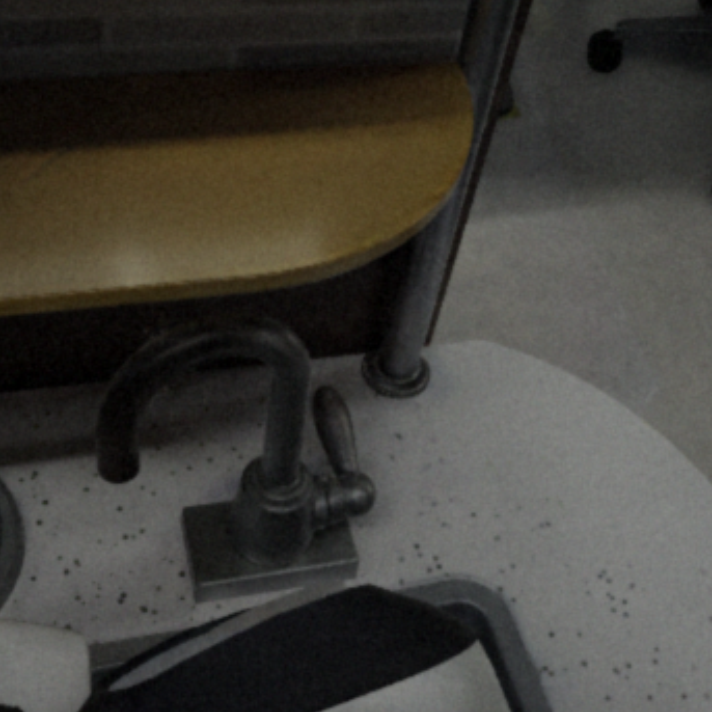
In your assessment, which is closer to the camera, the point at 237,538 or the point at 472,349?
the point at 237,538

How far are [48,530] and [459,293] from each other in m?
1.05

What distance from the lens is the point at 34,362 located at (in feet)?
2.12

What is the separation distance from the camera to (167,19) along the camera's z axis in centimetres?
46.7

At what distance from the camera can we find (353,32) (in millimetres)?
498

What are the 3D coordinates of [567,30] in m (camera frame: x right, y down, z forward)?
(0.411, -0.634, 2.115)

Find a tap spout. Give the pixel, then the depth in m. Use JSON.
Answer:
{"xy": [256, 337], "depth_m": 0.464}

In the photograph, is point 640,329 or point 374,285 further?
point 640,329

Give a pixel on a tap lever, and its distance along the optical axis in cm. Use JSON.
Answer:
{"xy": [343, 482], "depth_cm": 59.0}

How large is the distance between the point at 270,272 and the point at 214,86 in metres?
0.12

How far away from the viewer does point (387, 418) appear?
0.69m

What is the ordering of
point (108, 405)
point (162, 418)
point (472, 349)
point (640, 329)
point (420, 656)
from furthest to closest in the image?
point (640, 329), point (472, 349), point (162, 418), point (108, 405), point (420, 656)

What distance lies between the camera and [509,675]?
1.924ft

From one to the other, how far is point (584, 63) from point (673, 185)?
0.35 meters

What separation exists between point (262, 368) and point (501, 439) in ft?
0.52

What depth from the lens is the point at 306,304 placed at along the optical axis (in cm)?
67.0

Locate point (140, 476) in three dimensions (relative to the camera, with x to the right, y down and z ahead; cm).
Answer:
(-12.6, 7.0, 63.5)

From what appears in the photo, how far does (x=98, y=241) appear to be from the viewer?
411 millimetres

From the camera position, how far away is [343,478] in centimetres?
59.2
